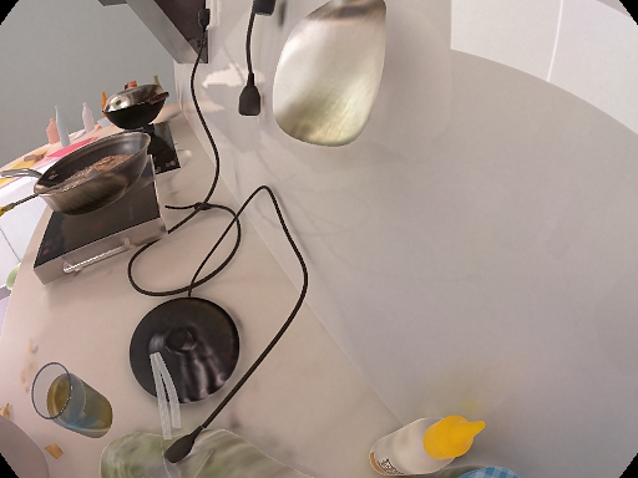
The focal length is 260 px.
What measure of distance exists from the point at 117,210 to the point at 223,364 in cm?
38.1

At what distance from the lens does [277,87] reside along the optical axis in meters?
0.173

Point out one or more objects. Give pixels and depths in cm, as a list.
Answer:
- induction cooker (100, 240): 35.4 cm
- black power cord (182, 447): 16.0 cm
- white sauce bottle (400, 461): 14.4 cm
- metal wok spatula (307, 56): 15.0 cm

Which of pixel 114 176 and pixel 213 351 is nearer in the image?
pixel 213 351

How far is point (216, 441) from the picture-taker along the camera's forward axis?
18.4 centimetres

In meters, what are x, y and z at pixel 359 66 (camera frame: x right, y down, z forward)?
(0.022, -0.093, 0.120)

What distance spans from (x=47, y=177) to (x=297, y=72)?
67.2cm

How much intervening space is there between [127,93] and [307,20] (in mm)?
1104

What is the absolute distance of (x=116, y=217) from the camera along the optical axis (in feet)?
1.325

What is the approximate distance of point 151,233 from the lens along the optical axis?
0.415 meters

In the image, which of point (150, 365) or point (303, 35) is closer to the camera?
point (303, 35)

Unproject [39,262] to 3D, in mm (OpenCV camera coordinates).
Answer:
(-515, 42, 289)

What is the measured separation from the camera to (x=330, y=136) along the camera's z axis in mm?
142

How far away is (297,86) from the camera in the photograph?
0.163 m

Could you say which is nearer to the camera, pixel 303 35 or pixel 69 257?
pixel 303 35

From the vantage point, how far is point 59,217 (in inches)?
15.37

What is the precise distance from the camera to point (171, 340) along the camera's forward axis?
275mm

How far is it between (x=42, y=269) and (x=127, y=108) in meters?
0.810
